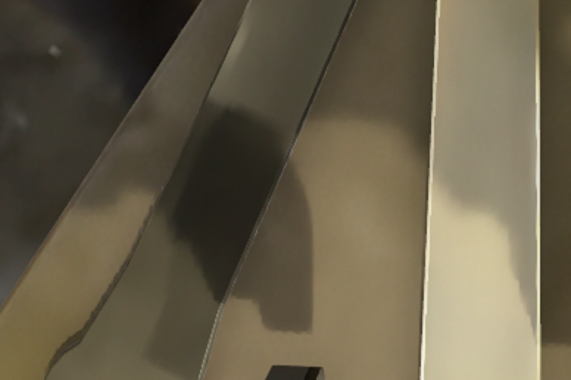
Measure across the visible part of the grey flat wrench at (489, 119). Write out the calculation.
Real span ≈ 1.7 cm
Edge pixels: (431, 119), (540, 119)
Span in pixels = 540 − 431 = 109 px
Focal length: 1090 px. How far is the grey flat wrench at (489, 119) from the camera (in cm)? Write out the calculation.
Depth = focal length × real span ÷ span in pixels = 1090 × 1.7 ÷ 109 = 17.0 cm
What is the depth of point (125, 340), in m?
0.180
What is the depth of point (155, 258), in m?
0.178
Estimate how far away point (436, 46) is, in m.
0.171
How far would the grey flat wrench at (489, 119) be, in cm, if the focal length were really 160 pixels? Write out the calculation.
Depth = focal length × real span ÷ span in pixels = 160 × 1.7 ÷ 109 = 2.5 cm
